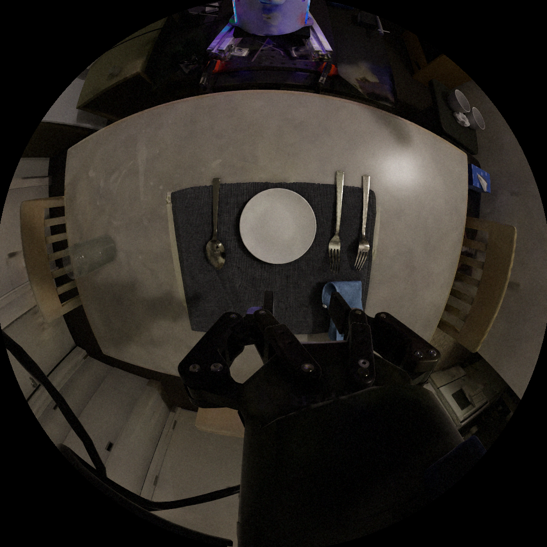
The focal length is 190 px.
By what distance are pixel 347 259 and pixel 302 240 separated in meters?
0.107

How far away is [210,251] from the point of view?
34.6cm

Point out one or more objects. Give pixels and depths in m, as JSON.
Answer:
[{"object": "spoon", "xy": [216, 258], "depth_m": 0.353}, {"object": "white plate", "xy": [280, 218], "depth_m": 0.340}, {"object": "glass container", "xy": [85, 252], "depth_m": 0.259}, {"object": "silver fork", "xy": [340, 173], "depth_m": 0.313}, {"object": "wooden chair", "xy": [486, 298], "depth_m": 0.320}]

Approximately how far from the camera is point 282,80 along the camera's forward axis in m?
0.259

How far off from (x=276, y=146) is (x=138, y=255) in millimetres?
379

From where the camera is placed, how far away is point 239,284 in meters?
0.388

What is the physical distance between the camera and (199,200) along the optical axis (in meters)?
0.331

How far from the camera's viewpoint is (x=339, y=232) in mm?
353

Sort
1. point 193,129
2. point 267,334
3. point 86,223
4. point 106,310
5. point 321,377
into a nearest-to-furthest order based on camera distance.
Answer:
point 321,377 < point 267,334 < point 193,129 < point 86,223 < point 106,310

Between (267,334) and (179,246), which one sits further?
(179,246)

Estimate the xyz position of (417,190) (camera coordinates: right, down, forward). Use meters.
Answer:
(0.327, -0.188, 0.318)

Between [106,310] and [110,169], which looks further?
[106,310]

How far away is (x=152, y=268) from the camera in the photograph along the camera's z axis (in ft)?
1.244

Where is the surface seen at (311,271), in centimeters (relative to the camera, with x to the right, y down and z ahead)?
(7.7, -0.5, 37.9)

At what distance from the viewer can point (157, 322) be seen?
428 millimetres

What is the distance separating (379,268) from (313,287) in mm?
157

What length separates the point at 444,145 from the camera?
0.878ft

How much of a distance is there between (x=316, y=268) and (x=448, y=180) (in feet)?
1.428
